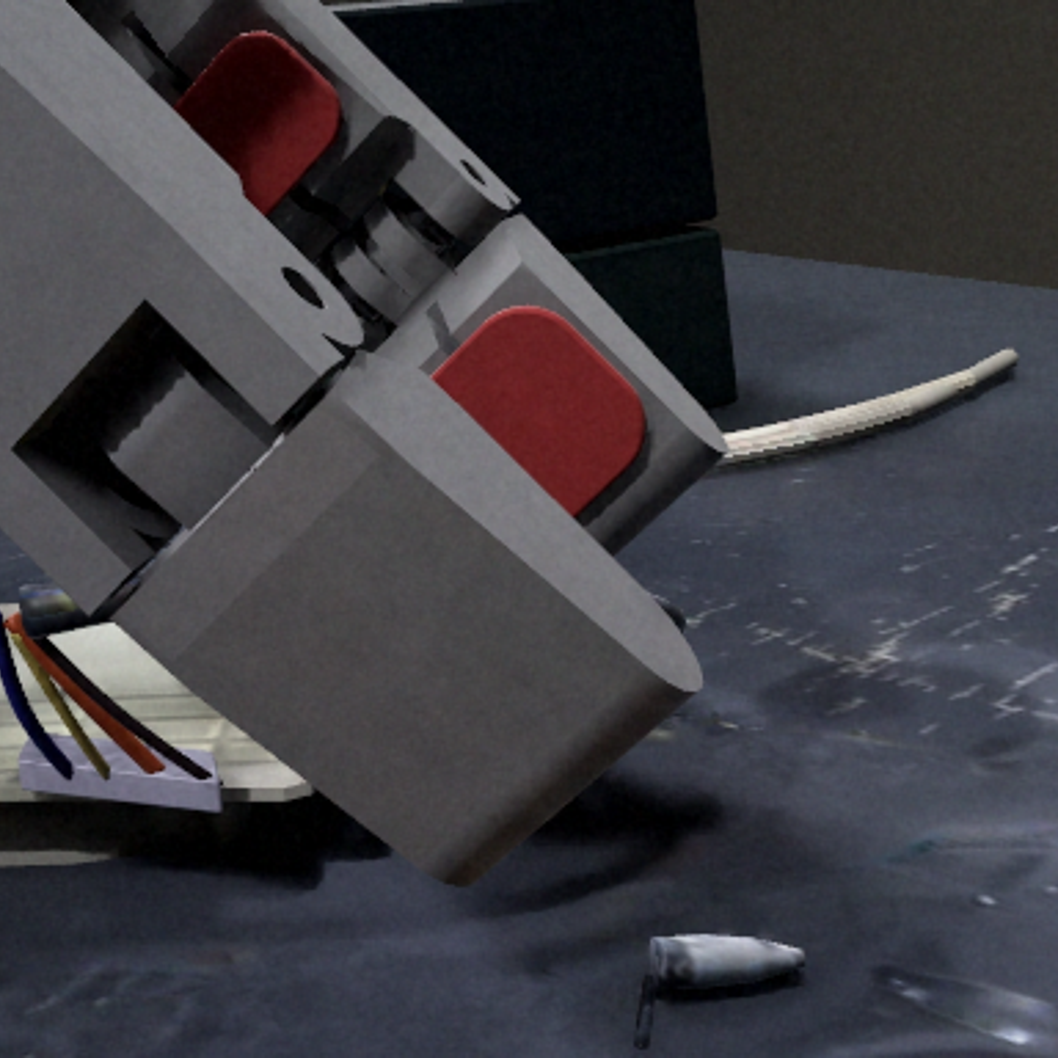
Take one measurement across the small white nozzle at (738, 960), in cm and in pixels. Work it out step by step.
Actual size: about 2.2 cm
Edges: (650, 960), (803, 960)
Apparent size = 803 - 650 = 153 px
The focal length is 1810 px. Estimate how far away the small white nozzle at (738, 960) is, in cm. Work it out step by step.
Distance = focal length * actual size / apparent size = 1810 * 2.2 / 153 = 26.0 cm
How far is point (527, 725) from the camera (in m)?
0.185
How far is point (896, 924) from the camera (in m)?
0.267
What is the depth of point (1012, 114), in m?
1.802
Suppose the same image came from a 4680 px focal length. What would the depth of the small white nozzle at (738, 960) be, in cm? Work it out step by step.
Distance = focal length * actual size / apparent size = 4680 * 2.2 / 153 = 67.3 cm
